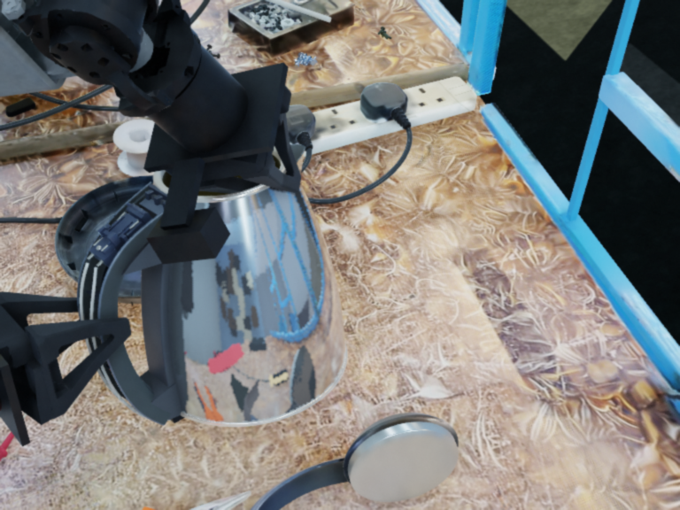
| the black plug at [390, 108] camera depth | 1.067 m. |
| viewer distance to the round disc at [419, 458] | 0.751 m. |
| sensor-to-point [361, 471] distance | 0.746 m. |
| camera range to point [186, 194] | 0.614 m. |
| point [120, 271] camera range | 0.684 m. |
